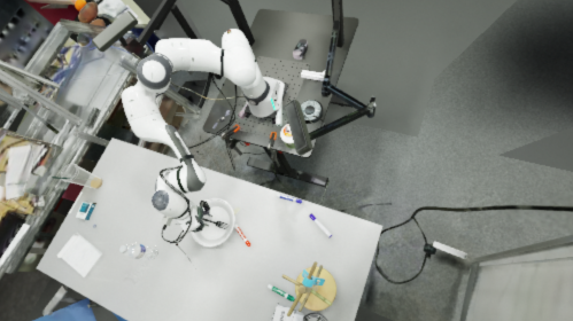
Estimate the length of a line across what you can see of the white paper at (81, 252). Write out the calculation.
Real size ≈ 13.4 cm
Opposite edges: (71, 265), (89, 243)
Size in the image = √((89 − 71)² + (265 − 243)²) = 28 px
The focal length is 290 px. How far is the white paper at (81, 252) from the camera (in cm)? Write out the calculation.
Depth = focal length × real size ÷ size in the image = 290 × 13.4 ÷ 28 = 138.8 cm
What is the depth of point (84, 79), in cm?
190.2
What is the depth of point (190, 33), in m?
2.13
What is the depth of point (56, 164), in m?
1.68
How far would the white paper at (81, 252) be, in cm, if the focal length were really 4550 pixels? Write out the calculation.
Depth = focal length × real size ÷ size in the image = 4550 × 13.4 ÷ 28 = 2177.5 cm
